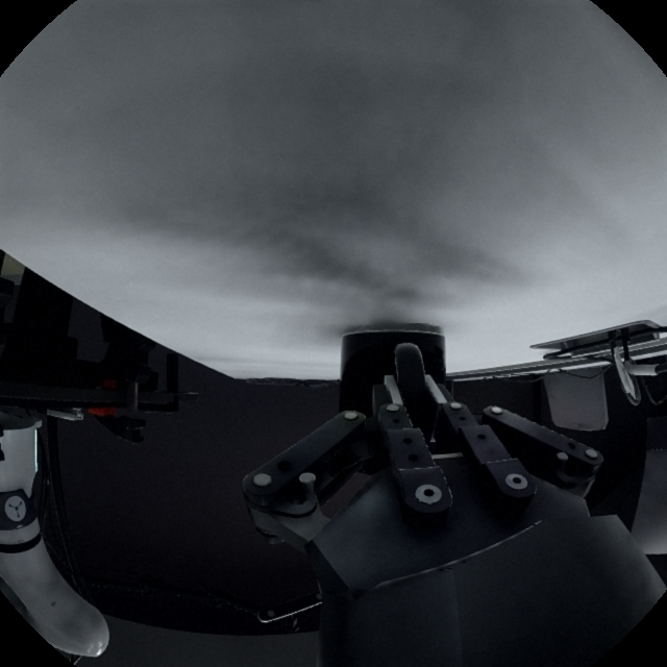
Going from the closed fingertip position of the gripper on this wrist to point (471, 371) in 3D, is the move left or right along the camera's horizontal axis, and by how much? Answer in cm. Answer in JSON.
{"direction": "right", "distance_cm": 33.6}

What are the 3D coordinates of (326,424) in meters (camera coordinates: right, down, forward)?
(-0.003, 0.035, 0.107)

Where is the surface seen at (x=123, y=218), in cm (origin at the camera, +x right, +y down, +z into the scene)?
(-6.0, -3.3, 6.3)

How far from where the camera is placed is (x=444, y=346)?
0.652 feet

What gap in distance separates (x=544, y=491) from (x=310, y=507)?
0.233ft

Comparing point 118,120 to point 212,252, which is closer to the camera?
point 118,120

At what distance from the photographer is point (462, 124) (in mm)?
38

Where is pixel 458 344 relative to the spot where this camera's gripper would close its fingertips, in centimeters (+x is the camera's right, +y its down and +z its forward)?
(8.7, -2.2, 11.7)

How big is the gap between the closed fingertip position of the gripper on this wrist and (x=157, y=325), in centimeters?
19.0

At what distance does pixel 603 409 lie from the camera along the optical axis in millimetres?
1074

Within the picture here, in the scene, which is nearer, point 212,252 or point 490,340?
point 212,252

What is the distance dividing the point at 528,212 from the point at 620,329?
12.53 inches

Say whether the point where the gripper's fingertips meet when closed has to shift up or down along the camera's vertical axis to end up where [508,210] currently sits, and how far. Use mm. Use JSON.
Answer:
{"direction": "up", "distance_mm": 65}

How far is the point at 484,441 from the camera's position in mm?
84

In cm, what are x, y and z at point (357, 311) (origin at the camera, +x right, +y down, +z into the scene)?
(1.4, -1.3, 16.3)

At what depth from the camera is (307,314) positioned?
17.0 cm

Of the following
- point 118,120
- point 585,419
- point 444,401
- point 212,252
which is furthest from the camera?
point 585,419

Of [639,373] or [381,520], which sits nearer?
[381,520]

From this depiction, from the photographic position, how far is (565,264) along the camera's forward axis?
8.5 centimetres

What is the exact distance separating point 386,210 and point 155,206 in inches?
2.36

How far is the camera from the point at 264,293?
0.133 m

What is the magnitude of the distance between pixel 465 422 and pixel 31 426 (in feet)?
1.570

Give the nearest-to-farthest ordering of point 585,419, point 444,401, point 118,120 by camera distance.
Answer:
point 118,120 < point 444,401 < point 585,419

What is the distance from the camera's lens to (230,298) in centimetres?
14.0

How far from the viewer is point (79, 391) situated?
217 millimetres

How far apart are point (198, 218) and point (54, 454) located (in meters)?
0.862

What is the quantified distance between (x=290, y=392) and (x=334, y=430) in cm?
195.6
